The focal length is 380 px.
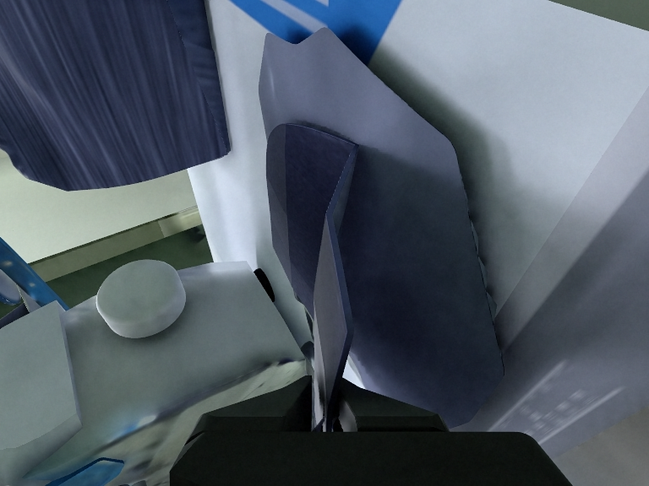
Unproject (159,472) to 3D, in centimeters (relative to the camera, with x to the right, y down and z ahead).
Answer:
(-14.4, 19.9, 33.4)

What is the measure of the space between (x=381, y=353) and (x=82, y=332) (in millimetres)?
254

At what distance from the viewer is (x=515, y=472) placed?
0.066 metres

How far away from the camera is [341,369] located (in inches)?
3.67

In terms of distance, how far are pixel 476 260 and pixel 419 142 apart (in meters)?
0.038

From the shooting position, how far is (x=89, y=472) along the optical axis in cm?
27.2

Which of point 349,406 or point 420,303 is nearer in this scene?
point 349,406

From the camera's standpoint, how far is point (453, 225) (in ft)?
0.370

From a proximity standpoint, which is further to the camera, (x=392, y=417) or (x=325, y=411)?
(x=325, y=411)

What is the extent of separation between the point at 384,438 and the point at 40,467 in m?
0.285

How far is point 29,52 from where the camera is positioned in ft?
0.850

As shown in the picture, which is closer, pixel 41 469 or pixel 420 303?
pixel 420 303

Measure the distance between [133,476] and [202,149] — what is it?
27.5 centimetres

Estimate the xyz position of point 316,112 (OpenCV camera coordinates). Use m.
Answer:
(-0.003, -0.053, 0.155)

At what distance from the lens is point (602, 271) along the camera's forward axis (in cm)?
9.1

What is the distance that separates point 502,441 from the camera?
7.3 cm

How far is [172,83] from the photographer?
274mm
